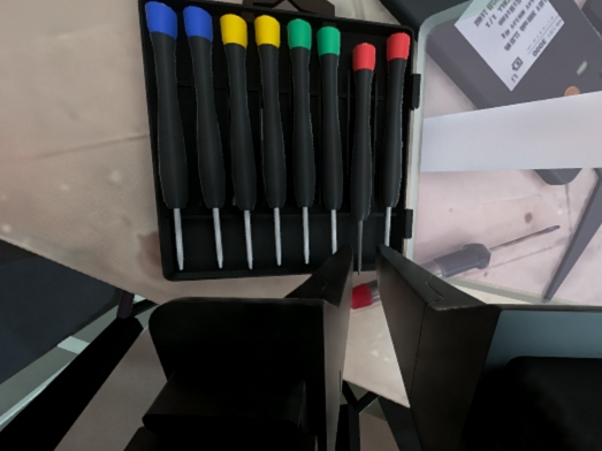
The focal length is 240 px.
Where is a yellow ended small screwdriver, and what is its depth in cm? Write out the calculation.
Pixel: (267, 48)
Edges: (266, 16), (280, 264)
Size in pixels = √((280 - 266)² + (264 - 16)²) = 248 px
Actual size ≈ 11.0 cm
Depth = focal length · actual size / size in pixels = 240 · 11.0 / 248 = 10.6 cm
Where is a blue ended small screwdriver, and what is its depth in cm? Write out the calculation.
Pixel: (211, 186)
Edges: (196, 7), (222, 263)
Size in pixels = √((222 - 196)² + (263 - 7)²) = 257 px
Actual size ≈ 10.8 cm
Depth = focal length · actual size / size in pixels = 240 · 10.8 / 257 = 10.1 cm
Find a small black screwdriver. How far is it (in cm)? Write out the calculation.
Pixel: (362, 208)
Edges: (358, 274), (364, 43)
Size in pixels = √((364 - 358)² + (274 - 43)²) = 231 px
Actual size ≈ 11.0 cm
Depth = focal length · actual size / size in pixels = 240 · 11.0 / 231 = 11.4 cm
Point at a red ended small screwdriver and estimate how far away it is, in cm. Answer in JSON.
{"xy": [390, 151], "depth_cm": 11.9}
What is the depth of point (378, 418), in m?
0.975
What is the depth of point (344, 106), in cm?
12.1
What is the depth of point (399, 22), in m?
0.123
